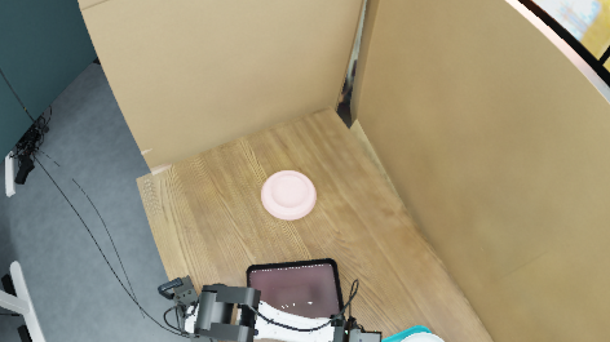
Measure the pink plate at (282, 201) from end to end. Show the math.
True size ≈ 17.8 cm
Endpoints: (270, 176), (307, 214)
Size in pixels = √((307 − 270)² + (214 − 176)²) = 53 px
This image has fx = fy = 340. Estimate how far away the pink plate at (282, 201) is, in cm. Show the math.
Distance from the camera = focal length × true size / size in pixels = 340 × 17.8 / 53 = 114.2 cm
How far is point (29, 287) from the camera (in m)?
1.440
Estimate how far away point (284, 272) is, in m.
0.991
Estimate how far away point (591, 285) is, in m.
0.561
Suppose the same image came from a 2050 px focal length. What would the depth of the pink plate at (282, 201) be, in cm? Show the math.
Distance from the camera = focal length × true size / size in pixels = 2050 × 17.8 / 53 = 688.5 cm
